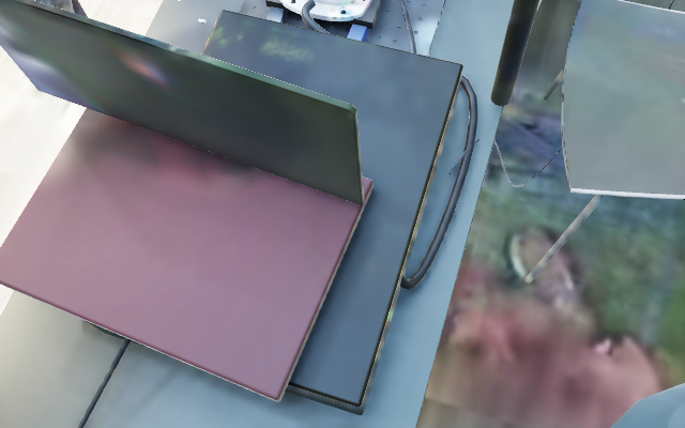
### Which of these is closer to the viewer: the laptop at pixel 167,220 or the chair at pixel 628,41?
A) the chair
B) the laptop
B)

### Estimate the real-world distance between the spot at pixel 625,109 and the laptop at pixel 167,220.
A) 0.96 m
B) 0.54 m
A)

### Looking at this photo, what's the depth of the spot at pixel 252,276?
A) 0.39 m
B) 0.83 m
B)

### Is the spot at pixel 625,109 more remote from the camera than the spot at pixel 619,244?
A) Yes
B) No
B)

